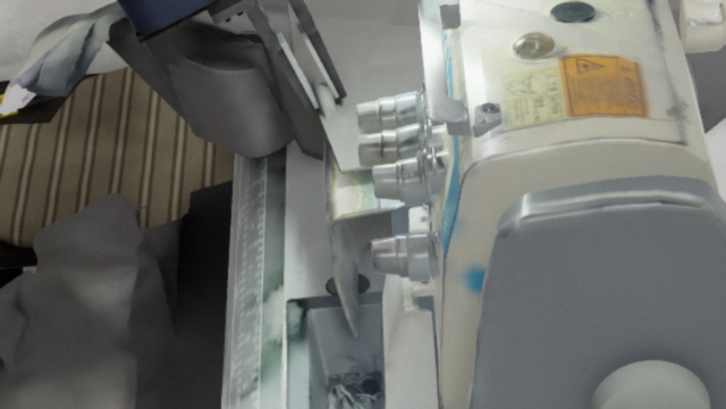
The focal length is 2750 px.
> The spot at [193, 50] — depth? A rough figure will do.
approximately 6 feet
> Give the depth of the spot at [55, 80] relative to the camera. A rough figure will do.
approximately 6 feet
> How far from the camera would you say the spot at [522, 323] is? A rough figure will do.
approximately 4 feet
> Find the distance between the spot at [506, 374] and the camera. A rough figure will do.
approximately 4 feet
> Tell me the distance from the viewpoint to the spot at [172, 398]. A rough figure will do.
approximately 6 feet
